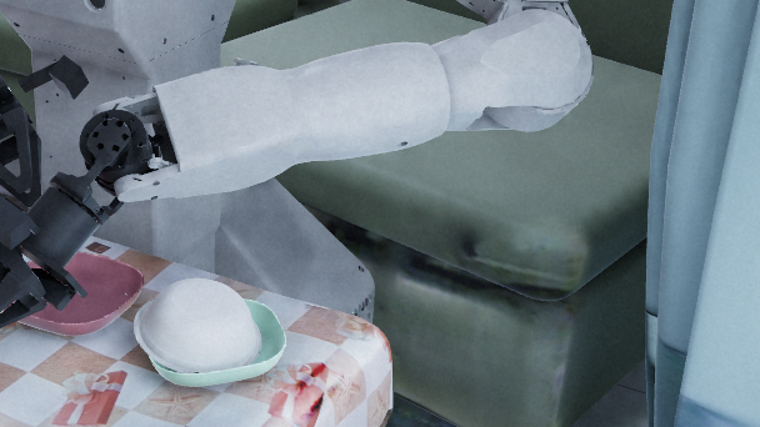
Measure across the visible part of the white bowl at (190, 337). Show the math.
Physical size ~ 12.7 cm
Opposite edges: (133, 325), (255, 325)
Apparent size = 255 - 133 = 122 px
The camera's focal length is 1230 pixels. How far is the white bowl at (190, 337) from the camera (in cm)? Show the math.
Depth = focal length * physical size / apparent size = 1230 * 12.7 / 122 = 128.0 cm
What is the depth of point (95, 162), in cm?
109.0
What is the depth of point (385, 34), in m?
2.46
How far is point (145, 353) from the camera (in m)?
1.31
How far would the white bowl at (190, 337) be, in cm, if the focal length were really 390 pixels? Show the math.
Depth = focal length * physical size / apparent size = 390 * 12.7 / 122 = 40.6 cm
